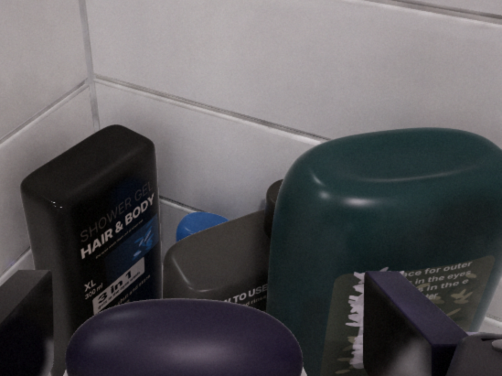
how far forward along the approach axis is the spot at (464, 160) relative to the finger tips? 6.3 centimeters.
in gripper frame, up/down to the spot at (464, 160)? Up 2.5 centimeters.
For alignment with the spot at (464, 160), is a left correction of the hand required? No.
